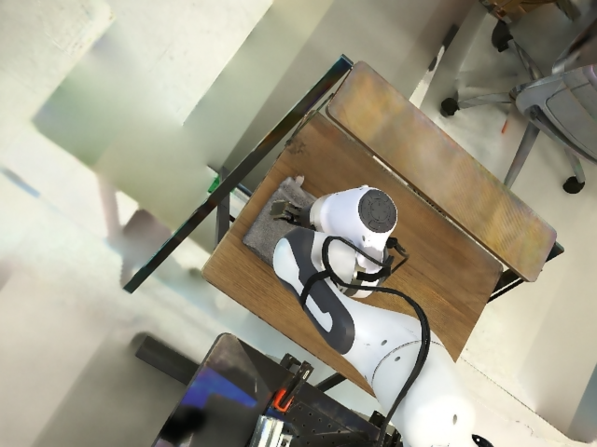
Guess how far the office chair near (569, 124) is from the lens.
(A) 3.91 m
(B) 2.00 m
(B)
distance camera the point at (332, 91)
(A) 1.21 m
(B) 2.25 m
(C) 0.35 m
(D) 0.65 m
(B)
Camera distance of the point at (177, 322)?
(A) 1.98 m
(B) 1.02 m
(A)
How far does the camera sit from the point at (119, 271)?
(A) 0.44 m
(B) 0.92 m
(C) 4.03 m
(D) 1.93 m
(D)
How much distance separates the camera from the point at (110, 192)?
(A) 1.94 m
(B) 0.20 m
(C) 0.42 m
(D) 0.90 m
(A)
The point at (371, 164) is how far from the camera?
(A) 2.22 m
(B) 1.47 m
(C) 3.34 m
(B)
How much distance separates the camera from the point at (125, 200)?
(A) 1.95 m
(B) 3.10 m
(A)
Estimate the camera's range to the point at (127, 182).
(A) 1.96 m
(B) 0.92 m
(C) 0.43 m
(A)
